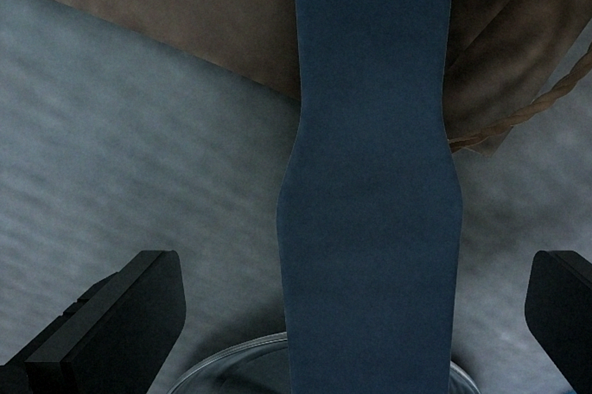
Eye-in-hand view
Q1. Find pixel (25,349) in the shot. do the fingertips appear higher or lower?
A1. higher

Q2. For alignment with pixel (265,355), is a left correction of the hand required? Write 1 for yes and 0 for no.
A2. 1

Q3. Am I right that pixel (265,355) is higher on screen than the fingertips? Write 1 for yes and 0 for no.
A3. 0

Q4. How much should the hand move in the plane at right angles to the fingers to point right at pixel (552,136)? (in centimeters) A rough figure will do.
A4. 5 cm right, 3 cm up

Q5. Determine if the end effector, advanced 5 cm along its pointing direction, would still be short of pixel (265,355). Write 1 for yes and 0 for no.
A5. 0

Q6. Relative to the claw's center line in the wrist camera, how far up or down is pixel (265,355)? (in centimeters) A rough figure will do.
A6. 6 cm down

